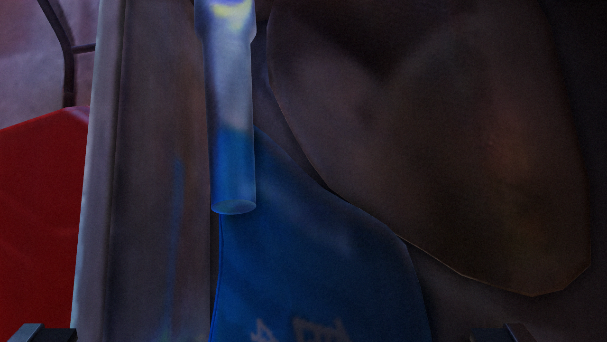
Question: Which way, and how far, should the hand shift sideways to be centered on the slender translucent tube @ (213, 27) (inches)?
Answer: 1.2 inches left

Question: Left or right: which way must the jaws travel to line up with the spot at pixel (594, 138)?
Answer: Right

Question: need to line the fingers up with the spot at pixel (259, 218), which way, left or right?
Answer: Left

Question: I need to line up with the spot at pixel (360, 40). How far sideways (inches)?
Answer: 1.3 inches right

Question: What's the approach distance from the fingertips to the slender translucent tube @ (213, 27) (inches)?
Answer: About 3.7 inches

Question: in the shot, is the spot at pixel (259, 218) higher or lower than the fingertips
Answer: Higher

